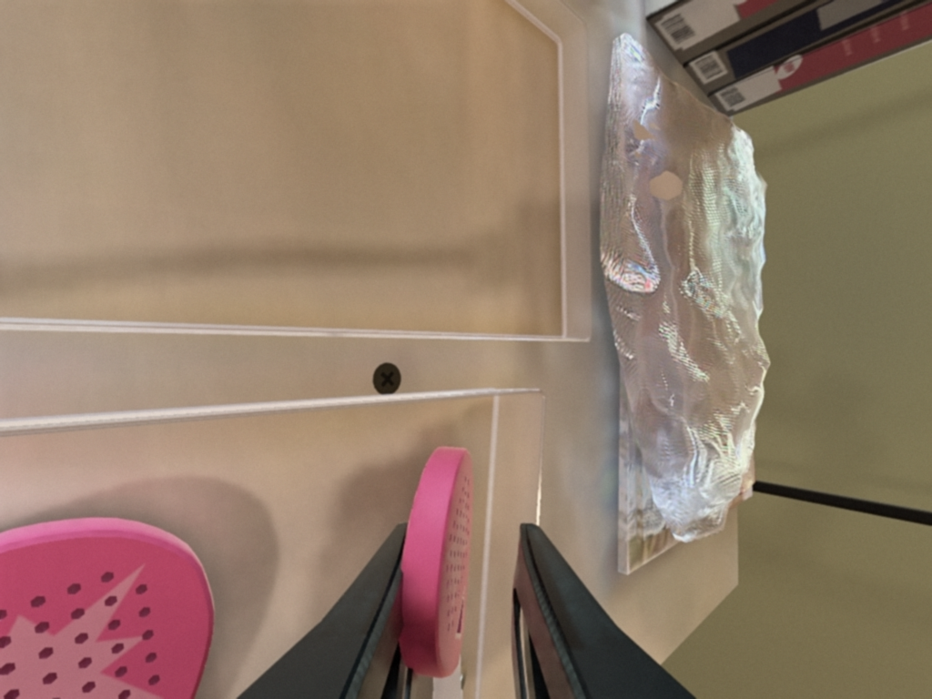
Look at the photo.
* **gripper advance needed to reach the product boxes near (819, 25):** 17 centimeters
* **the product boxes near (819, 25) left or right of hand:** right
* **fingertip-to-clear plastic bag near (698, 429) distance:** 13 centimeters
